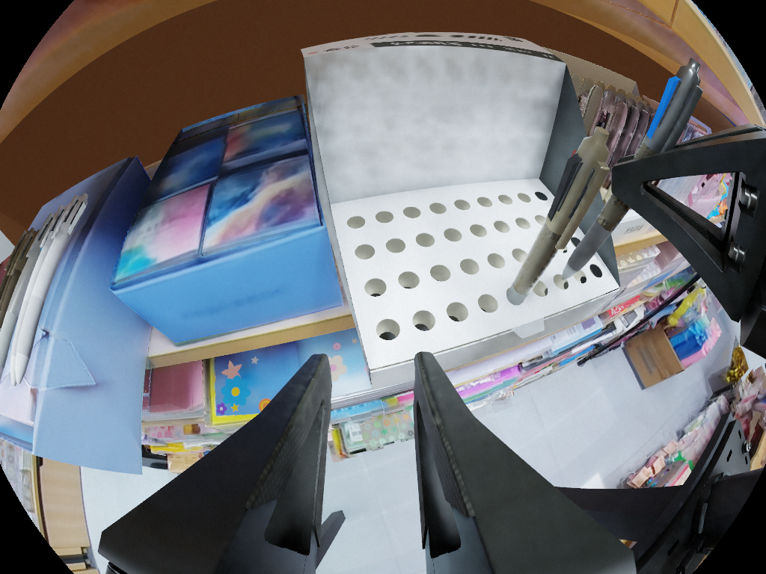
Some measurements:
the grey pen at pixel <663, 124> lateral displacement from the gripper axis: 0.11 m right.
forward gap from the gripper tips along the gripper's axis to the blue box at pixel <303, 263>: 0.07 m.
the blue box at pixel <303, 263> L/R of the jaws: Left.
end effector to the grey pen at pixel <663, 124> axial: 0.02 m.
